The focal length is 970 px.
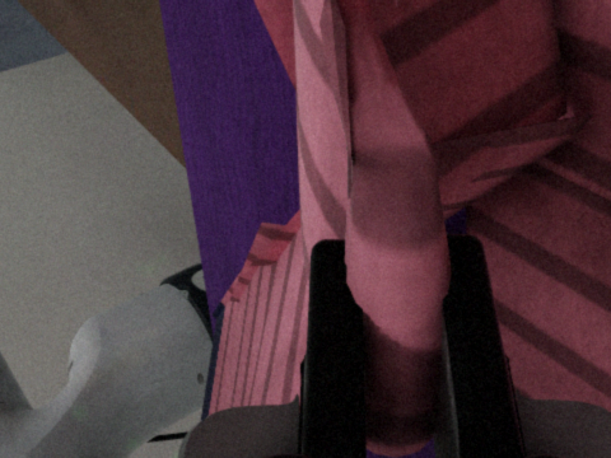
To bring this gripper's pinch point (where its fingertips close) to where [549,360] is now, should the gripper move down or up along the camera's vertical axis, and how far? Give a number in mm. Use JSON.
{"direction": "down", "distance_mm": 27}

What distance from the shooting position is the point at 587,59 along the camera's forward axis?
0.212 metres

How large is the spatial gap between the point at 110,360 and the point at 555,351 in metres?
0.547

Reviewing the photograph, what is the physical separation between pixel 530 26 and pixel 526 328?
0.305 ft

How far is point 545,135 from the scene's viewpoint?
0.214m

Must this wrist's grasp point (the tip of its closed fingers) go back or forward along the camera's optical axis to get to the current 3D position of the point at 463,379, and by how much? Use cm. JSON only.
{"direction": "back", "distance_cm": 3.0}

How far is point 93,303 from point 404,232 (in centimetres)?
148.0

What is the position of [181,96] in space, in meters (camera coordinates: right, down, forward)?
(-0.055, -0.059, 0.430)

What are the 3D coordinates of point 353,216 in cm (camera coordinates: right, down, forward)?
(0.6, -0.1, 11.4)

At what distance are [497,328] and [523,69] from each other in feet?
0.378

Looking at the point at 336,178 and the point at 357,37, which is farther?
the point at 336,178

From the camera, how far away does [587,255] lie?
0.235 m

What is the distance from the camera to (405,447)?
0.396 feet

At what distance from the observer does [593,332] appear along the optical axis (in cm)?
24.3

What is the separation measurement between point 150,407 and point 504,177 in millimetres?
571

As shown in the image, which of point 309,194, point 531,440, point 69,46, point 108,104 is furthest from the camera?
point 108,104

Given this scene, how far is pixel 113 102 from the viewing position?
2021 millimetres

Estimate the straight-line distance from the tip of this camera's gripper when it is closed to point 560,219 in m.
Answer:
0.120

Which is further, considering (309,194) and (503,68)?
(503,68)

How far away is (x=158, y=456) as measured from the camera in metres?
1.308

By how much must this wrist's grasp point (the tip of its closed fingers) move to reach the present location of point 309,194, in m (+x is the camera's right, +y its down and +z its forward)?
(-0.011, -0.015, 0.043)

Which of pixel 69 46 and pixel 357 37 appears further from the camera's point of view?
pixel 69 46

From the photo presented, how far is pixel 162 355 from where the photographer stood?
2.528 ft

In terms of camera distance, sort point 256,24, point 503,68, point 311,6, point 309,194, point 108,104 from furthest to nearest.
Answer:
point 108,104 > point 256,24 > point 503,68 > point 309,194 > point 311,6

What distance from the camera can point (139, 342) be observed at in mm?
769

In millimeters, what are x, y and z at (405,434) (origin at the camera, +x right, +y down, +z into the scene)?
(12, 25, 117)

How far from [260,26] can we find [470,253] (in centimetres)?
24.1
